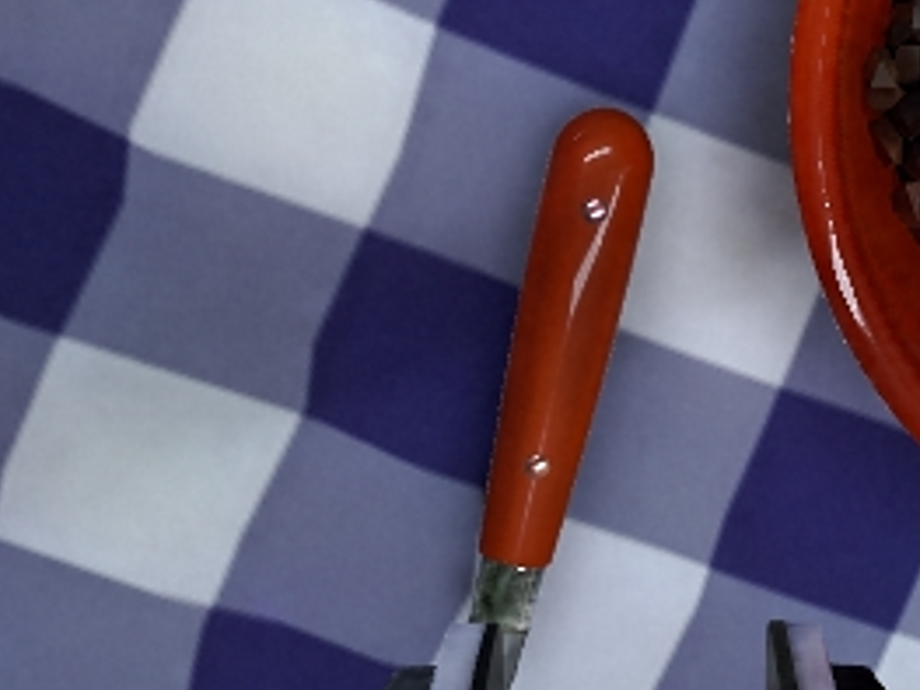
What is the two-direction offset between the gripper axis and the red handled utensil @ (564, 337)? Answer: left by 1.5 centimeters; up by 2.0 centimeters
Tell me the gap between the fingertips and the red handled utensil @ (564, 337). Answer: 8.4 centimeters
